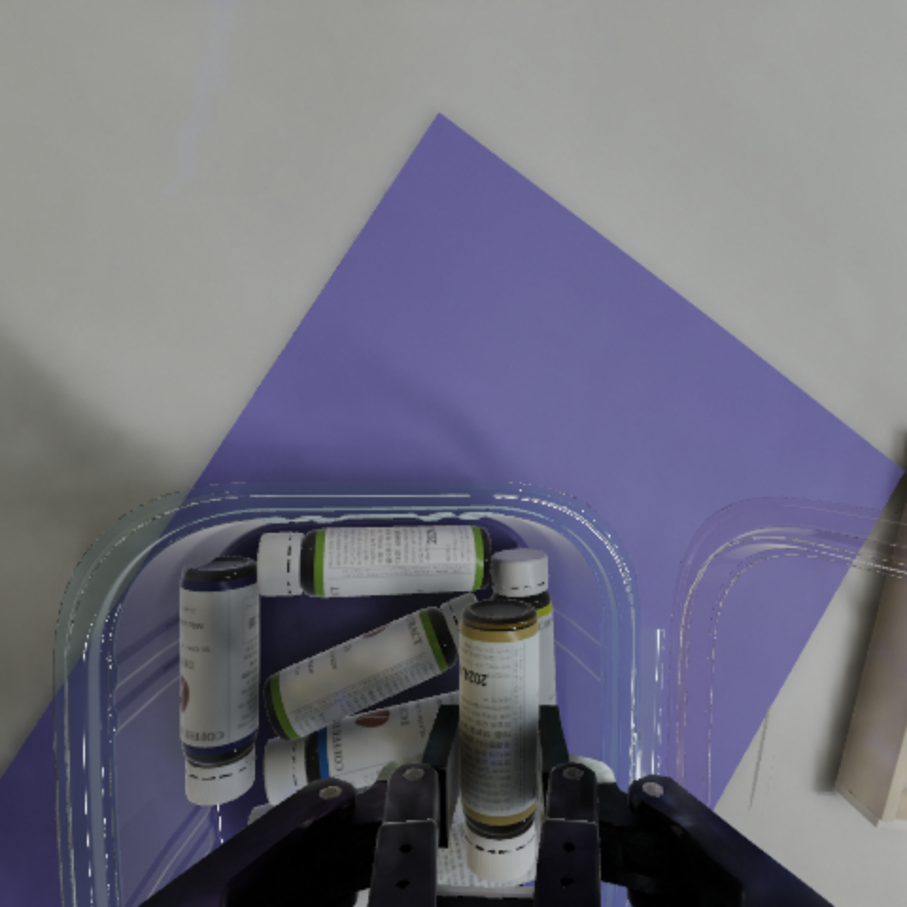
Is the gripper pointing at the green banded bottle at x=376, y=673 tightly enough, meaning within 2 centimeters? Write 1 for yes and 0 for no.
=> 0
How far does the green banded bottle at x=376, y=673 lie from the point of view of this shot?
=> Roughly 20.0 centimeters
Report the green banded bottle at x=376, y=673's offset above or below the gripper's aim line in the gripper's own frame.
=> 1.6 centimeters up
